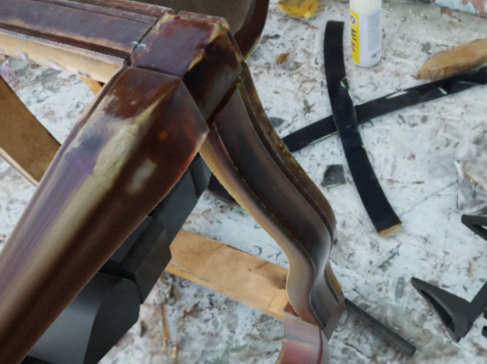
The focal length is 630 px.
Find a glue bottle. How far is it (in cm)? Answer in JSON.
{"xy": [360, 12], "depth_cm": 107.3}
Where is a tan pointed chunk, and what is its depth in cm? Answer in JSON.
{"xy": [470, 51], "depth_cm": 114.5}
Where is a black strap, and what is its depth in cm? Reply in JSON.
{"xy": [434, 91], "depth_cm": 111.9}
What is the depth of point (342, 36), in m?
1.229
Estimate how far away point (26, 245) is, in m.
0.381
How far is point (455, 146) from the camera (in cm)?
105.2
